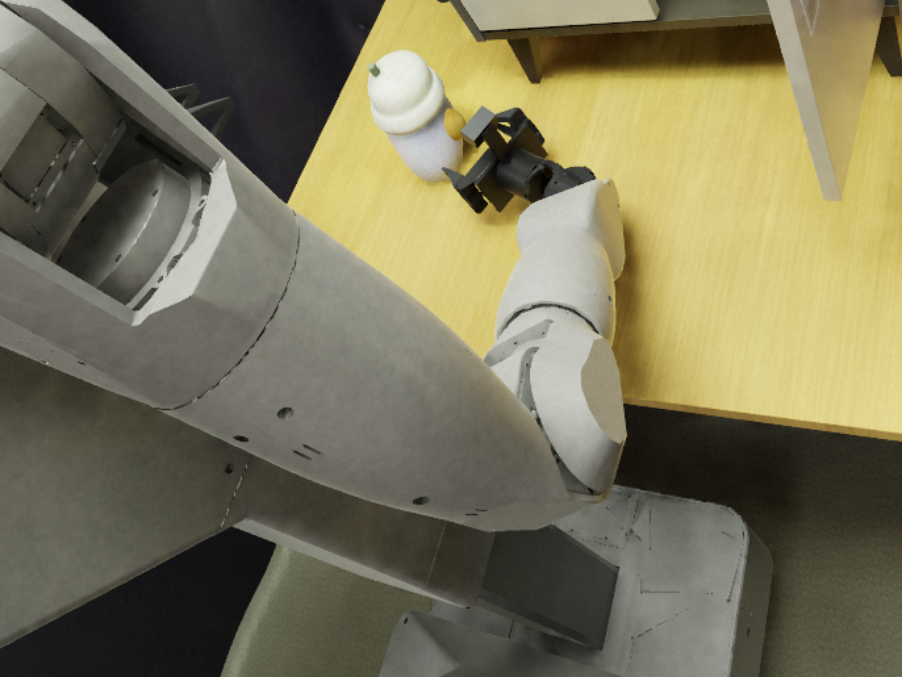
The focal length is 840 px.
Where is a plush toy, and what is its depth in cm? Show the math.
Position in the image: (408, 83)
Edges: (386, 134), (447, 98)
Size in the image = √((447 − 386)² + (134 − 98)²) = 71 px
Actual size ≈ 9.8 cm
Depth = focal length × actual size / size in the image = 840 × 9.8 / 71 = 115.9 cm
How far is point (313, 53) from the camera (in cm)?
193.0
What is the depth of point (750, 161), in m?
1.008
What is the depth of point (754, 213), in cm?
96.7
